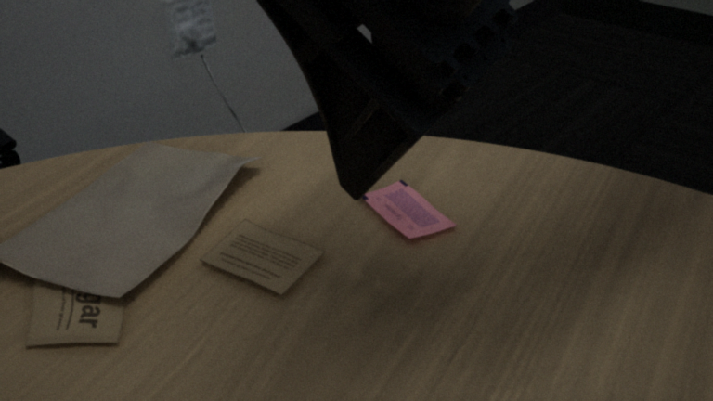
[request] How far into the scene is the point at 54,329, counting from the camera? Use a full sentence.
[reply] The point at 54,329 has a depth from the camera of 413 millimeters.
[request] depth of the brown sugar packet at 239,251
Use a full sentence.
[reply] The brown sugar packet at 239,251 sits 466 millimeters from the camera.
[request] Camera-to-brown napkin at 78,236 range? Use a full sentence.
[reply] The picture puts the brown napkin at 78,236 at a depth of 483 millimeters.
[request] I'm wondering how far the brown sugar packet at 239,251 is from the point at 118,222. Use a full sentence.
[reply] The real-world distance between the point at 118,222 and the brown sugar packet at 239,251 is approximately 89 millimeters.
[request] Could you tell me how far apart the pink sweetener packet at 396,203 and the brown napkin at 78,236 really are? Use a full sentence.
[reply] A straight line from the pink sweetener packet at 396,203 to the brown napkin at 78,236 would be 200 millimeters long.
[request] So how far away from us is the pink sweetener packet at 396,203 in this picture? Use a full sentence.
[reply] Measured from the camera, the pink sweetener packet at 396,203 is 503 millimeters away.
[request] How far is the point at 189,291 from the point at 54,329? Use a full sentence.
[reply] The direct distance between the point at 189,291 and the point at 54,329 works out to 74 millimeters.
